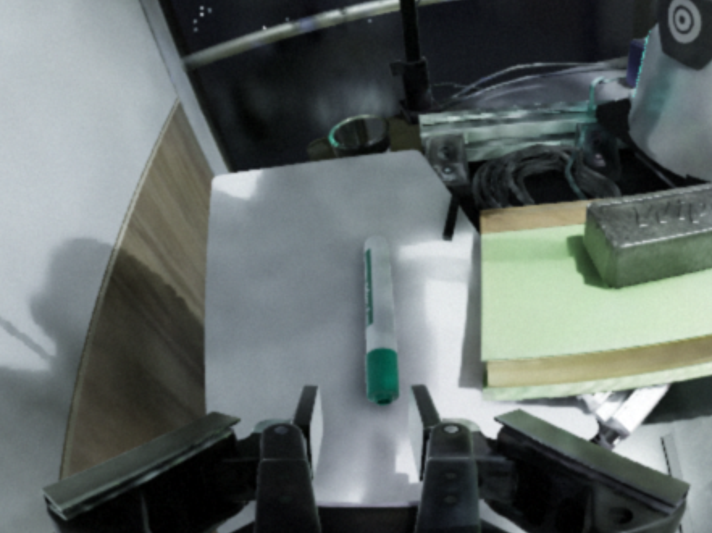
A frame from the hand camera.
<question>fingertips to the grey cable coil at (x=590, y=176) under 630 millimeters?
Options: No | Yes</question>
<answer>Yes</answer>
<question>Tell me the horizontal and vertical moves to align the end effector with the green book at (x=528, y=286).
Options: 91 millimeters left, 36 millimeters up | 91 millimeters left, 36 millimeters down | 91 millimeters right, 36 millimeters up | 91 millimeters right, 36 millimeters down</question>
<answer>91 millimeters right, 36 millimeters up</answer>
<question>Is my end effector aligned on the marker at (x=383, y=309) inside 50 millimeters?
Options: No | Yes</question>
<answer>Yes</answer>
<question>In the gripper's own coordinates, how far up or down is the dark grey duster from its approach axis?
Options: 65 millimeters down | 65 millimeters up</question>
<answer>65 millimeters up</answer>
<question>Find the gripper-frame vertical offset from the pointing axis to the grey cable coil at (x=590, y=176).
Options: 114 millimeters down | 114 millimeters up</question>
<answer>114 millimeters up</answer>
